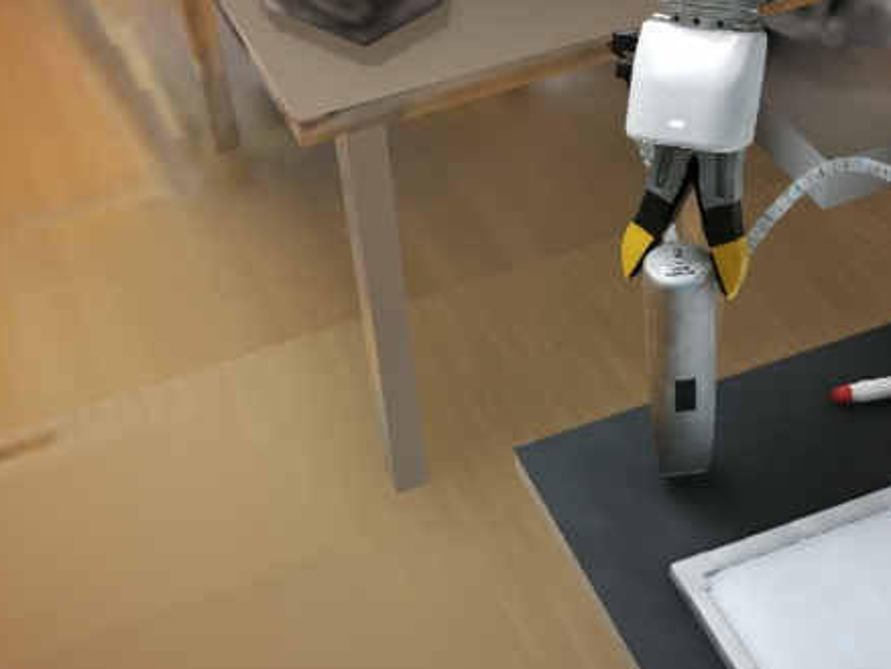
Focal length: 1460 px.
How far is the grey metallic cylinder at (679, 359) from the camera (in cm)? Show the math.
Real size ≈ 5.0 cm
Edge pixels: (646, 359), (715, 359)
Size in the image = 715 - 646 = 69 px
Depth = focal length * real size / size in the image = 1460 * 5.0 / 69 = 105.8 cm
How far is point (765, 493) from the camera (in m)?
1.162
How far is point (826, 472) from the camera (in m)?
1.174
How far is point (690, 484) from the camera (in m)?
1.171
